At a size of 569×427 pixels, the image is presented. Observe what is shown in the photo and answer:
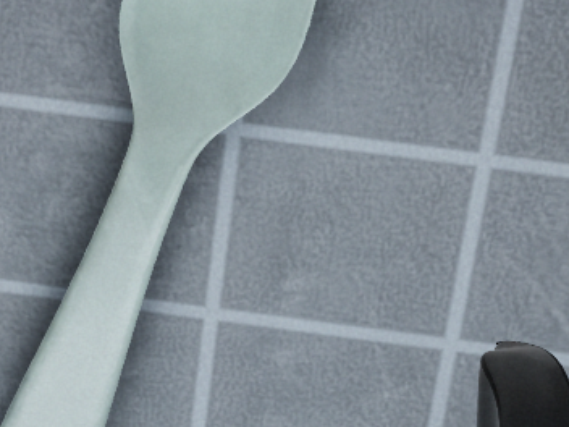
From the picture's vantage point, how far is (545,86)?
223 millimetres

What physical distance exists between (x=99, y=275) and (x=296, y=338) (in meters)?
0.04

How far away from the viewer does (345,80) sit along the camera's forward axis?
0.733 feet

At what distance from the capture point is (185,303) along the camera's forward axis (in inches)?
9.45

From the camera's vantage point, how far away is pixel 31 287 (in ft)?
0.79

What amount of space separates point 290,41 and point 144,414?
3.37 inches

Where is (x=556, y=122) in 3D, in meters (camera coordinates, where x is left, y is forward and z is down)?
(-0.051, 0.226, -0.017)

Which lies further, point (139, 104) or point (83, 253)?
point (83, 253)

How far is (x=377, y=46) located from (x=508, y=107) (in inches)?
1.07

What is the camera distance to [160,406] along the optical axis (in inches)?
9.76

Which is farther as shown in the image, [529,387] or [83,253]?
[83,253]

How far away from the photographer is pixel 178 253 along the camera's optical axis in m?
0.24

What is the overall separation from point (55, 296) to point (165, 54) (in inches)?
2.25

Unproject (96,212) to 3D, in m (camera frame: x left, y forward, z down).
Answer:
(0.037, 0.234, 0.000)

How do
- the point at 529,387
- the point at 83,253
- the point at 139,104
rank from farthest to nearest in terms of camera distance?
the point at 83,253
the point at 139,104
the point at 529,387

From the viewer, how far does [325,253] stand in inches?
9.27

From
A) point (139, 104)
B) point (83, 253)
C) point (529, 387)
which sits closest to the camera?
point (529, 387)

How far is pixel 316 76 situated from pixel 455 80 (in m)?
0.03

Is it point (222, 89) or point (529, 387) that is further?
point (222, 89)

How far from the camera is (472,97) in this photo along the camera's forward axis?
0.22 m

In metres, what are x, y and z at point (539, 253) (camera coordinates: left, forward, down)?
(-0.049, 0.235, 0.008)

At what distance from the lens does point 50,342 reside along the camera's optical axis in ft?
0.76

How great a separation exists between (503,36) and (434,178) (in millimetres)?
30
